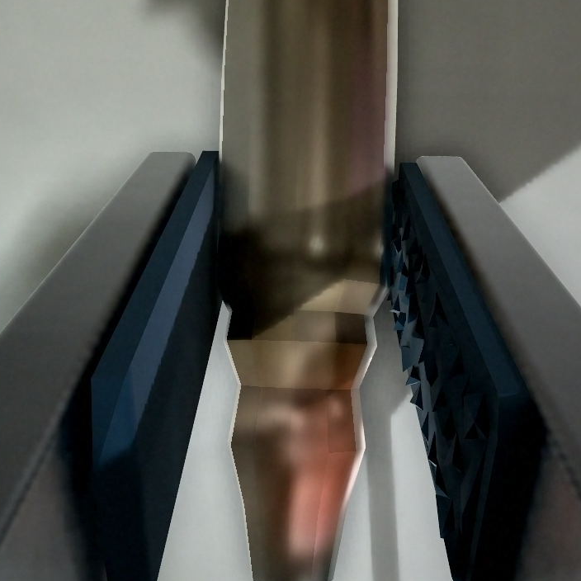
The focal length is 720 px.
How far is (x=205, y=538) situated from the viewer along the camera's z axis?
107 mm

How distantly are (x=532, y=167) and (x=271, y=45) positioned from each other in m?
0.051

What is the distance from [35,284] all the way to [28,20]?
0.141 feet

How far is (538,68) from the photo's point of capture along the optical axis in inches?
4.56

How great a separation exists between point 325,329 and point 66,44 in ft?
0.226

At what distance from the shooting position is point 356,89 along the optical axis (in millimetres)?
83

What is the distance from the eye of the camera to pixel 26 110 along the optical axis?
0.115m

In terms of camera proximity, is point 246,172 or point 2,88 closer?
point 246,172

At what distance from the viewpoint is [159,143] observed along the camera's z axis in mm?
114

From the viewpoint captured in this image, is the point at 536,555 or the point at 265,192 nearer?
the point at 536,555

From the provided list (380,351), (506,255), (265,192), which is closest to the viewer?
(506,255)

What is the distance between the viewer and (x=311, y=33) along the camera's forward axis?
0.269 ft

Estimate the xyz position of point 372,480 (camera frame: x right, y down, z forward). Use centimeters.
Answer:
(1.2, 2.9, 10.8)

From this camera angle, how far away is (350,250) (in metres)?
0.081

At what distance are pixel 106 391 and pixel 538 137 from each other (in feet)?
0.303

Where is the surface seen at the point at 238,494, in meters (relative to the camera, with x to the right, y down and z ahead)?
(-0.008, 0.031, 0.108)

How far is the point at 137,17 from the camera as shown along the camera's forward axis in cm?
11.7
